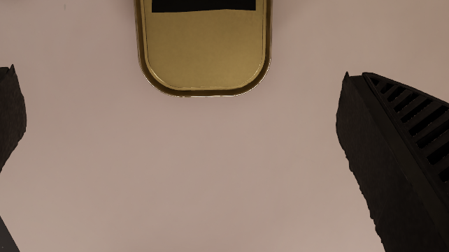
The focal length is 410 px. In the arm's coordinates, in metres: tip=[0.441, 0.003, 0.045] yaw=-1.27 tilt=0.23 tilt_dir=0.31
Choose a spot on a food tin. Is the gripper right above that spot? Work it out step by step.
Food tin: at (217, 3)
Going straight down, the gripper lands at: (191, 61)
Gap right in the image ≈ 0.011 m
Gap up in the image ≈ 0.025 m
Image right, in the arm's axes = (cos(yaw), sin(yaw)) = (cos(-1.27), sin(-1.27)) = (0.296, -0.955)
Image up, in the arm's axes = (-sin(yaw), cos(yaw)) = (0.955, 0.296)
Move = gap right * image right + gap up * image up = 0.011 * (0.296, -0.955) + 0.025 * (0.955, 0.296) = (0.027, -0.003) m
Target = tip + move = (0.441, 0.003) + (0.027, -0.003) = (0.468, 0.000) m
Length of the move = sqrt(0.027^2 + (-0.003)^2) = 0.027 m
Lined up (within 0.02 m)? 0.027 >= 0.02, so no
